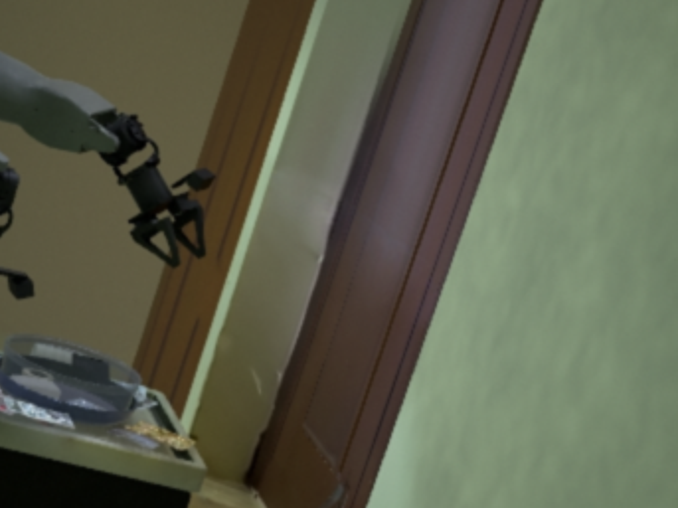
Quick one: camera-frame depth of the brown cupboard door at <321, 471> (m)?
Around 2.68 m.
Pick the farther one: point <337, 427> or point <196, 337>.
Point <196, 337>.
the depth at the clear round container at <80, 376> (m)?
Around 2.69 m.
